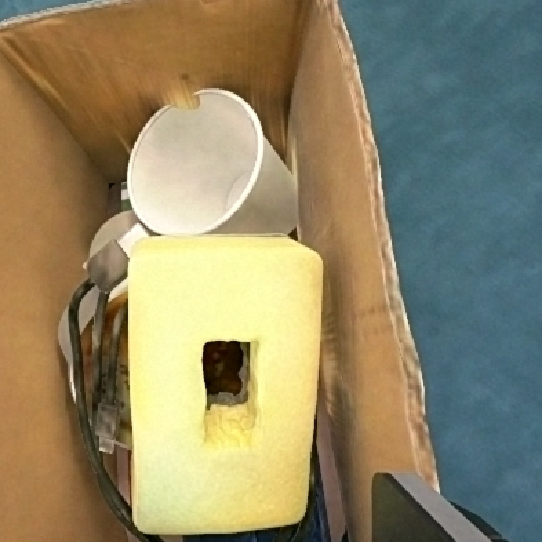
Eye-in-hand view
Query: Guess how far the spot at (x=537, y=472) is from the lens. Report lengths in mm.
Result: 292
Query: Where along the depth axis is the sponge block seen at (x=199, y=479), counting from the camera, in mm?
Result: 184
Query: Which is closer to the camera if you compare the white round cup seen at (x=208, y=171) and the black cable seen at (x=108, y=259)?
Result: black cable
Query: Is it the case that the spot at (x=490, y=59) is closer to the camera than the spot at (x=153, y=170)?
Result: Nope
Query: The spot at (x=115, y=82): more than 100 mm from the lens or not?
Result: Yep
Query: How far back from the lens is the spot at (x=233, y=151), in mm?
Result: 280
